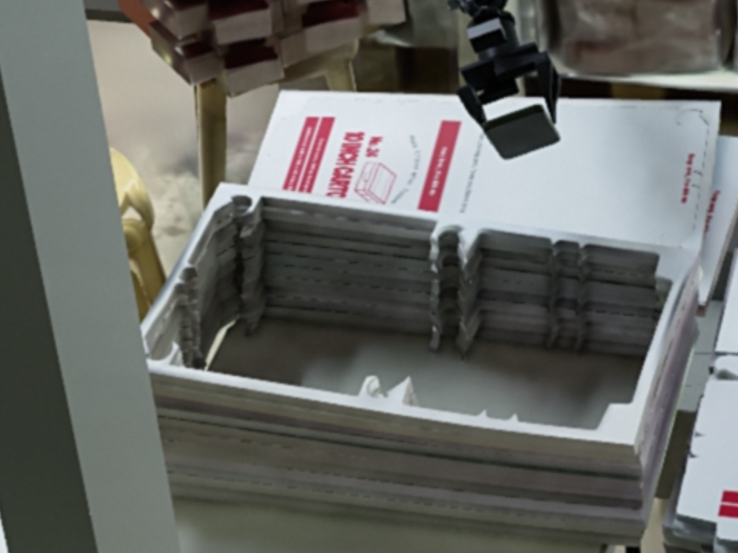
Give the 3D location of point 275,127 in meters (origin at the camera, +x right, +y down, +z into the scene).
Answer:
(-0.137, -0.217, 4.034)

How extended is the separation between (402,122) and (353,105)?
0.293 ft

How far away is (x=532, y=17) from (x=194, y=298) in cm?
179.7

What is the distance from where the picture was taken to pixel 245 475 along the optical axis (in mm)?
3432

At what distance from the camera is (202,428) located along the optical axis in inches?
134.09

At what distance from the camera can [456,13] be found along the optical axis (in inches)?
195.53

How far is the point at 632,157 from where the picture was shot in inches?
153.32

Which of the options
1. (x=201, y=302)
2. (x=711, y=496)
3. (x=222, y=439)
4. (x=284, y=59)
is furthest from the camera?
(x=284, y=59)

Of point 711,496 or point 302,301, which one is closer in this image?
point 711,496

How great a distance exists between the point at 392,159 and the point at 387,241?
13.37 inches

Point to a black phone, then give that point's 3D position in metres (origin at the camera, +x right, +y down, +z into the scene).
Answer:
(513,134), at (0.181, -0.178, 3.477)

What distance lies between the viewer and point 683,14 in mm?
5122

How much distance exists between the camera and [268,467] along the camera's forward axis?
3.406m

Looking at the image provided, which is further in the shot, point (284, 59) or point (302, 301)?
point (284, 59)

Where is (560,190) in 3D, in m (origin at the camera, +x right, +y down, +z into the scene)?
(0.265, -0.120, 3.849)

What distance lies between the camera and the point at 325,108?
4.061 metres

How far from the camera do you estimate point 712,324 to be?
14.403 ft

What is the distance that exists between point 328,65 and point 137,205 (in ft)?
1.754
